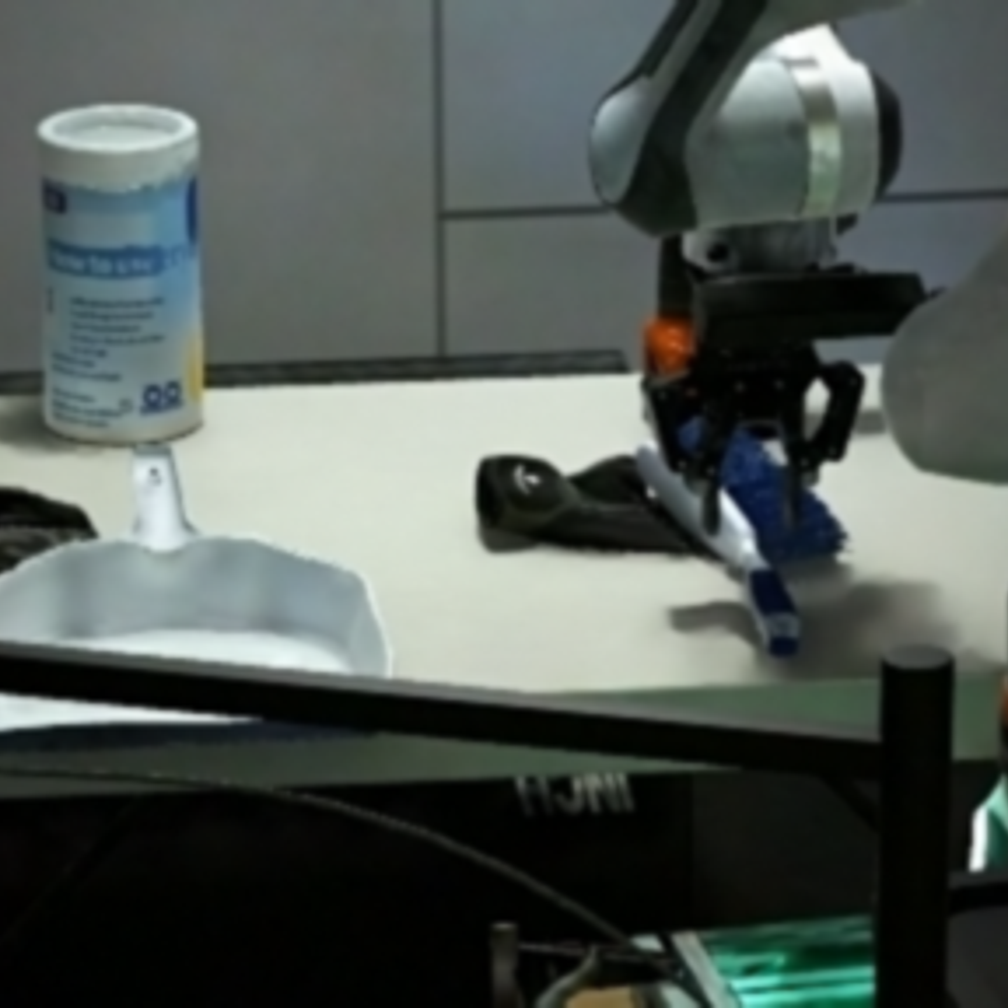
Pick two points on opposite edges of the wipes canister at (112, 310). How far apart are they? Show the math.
Physical size ≈ 10.6 cm
Opposite edges: (42, 312), (198, 308)
Size in the image = √((198 − 42)² + (312 − 308)²) = 156 px
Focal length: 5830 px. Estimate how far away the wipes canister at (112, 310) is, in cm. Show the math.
Depth = focal length × physical size ÷ size in the image = 5830 × 10.6 ÷ 156 = 396.1 cm
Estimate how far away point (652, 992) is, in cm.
335.4
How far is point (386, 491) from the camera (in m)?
3.854
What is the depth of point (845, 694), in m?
3.528
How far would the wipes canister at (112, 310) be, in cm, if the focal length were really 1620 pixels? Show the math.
Depth = focal length × physical size ÷ size in the image = 1620 × 10.6 ÷ 156 = 110.1 cm
